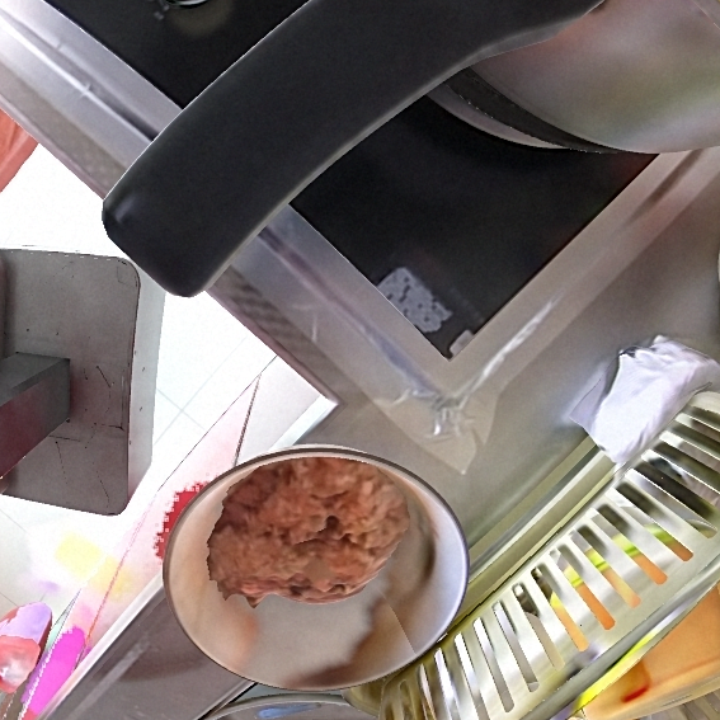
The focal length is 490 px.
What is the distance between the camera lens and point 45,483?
825 mm

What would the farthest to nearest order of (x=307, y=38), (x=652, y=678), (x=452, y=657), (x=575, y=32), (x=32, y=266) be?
(x=32, y=266), (x=452, y=657), (x=652, y=678), (x=575, y=32), (x=307, y=38)

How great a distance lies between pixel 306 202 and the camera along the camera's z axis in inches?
11.48

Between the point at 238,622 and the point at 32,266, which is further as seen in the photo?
the point at 32,266

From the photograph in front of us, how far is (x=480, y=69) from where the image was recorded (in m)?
0.20

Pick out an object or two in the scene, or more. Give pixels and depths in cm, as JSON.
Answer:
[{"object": "green dish rack", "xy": [667, 605], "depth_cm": 18.8}, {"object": "white bowl", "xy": [268, 631], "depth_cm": 32.8}, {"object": "ground meat", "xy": [273, 522], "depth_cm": 30.4}]

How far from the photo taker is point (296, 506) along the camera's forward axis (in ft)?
0.98

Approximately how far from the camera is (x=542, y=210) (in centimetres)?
30.9

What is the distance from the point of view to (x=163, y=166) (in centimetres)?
8.7

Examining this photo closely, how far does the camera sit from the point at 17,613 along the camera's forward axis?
34.53 inches

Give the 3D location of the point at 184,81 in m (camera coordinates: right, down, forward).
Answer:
(-0.109, -0.177, 0.264)

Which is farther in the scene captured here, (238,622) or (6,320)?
(6,320)

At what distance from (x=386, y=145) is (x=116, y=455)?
782 millimetres

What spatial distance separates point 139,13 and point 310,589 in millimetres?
415

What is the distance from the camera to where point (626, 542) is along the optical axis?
26.6 centimetres

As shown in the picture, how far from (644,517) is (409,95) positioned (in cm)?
34.6

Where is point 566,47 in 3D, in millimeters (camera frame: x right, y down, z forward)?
(73, -118, 146)

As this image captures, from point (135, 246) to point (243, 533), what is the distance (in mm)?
260
